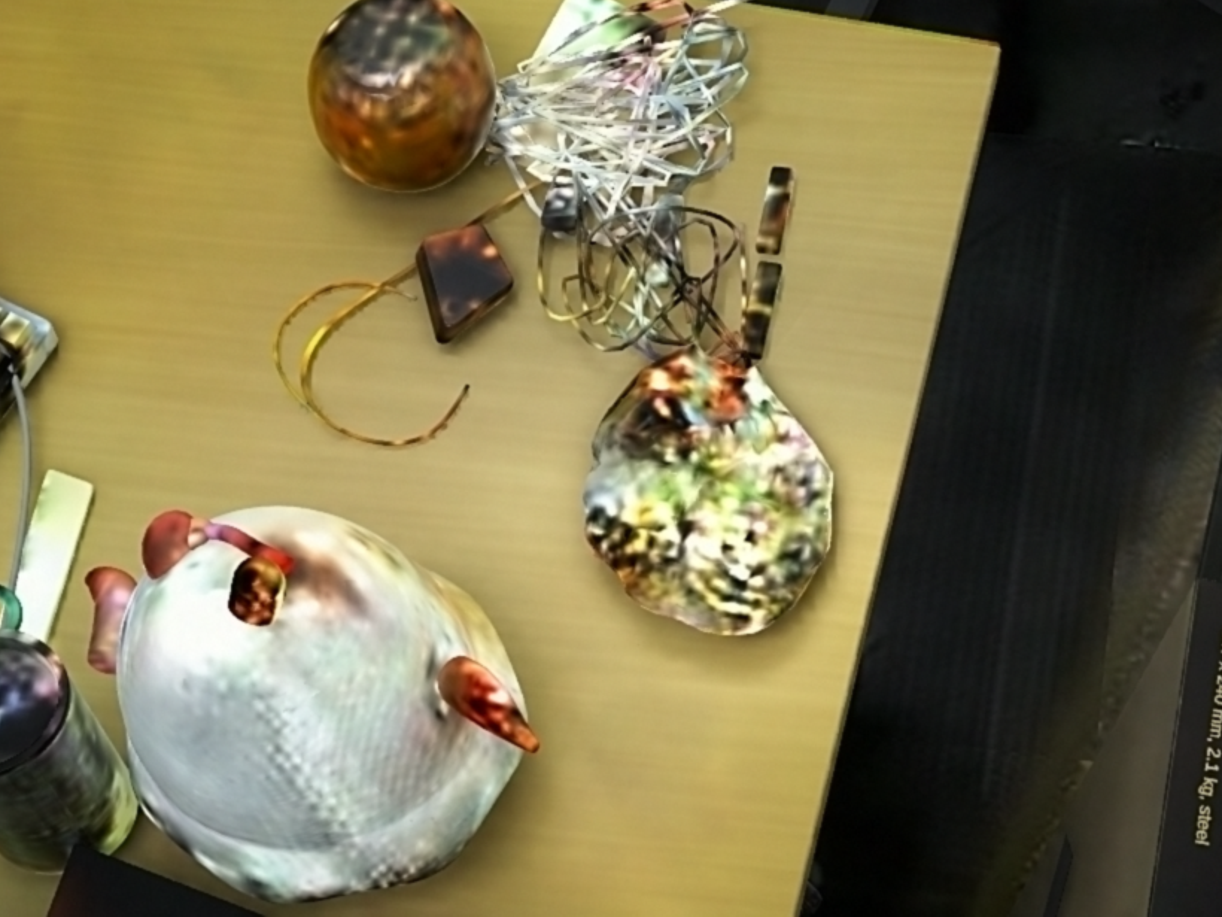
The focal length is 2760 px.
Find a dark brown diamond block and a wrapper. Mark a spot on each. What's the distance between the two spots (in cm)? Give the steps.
Dark brown diamond block: at (468, 264), depth ≈ 156.6 cm
Wrapper: at (713, 518), depth ≈ 144.8 cm
Difference across the image ≈ 19.5 cm
Depth difference = 156.6 − 144.8 = 11.8 cm
Total distance = √(difference across the image² + depth difference²) = √(19.5² + 11.8²) = 22.8 cm
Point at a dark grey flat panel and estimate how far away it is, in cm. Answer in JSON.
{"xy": [1188, 717], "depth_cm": 150.8}
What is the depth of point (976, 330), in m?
2.417
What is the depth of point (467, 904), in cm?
138.2
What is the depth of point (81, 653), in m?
1.475
